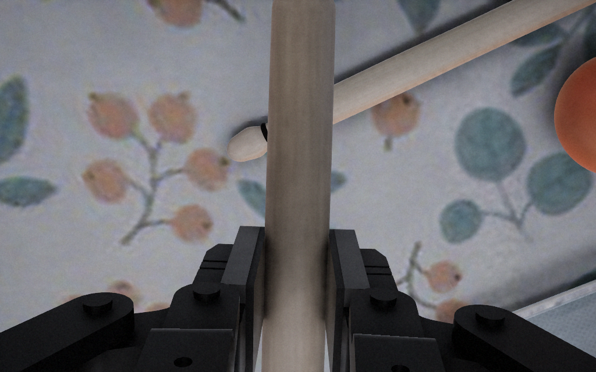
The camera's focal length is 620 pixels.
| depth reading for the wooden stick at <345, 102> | 25.8 centimetres. |
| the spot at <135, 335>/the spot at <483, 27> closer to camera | The spot at <135, 335>. |
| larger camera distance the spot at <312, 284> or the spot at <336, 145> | The spot at <336, 145>. |
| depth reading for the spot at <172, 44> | 26.3 centimetres. |
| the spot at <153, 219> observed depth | 29.7 centimetres. |
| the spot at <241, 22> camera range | 25.9 centimetres. |
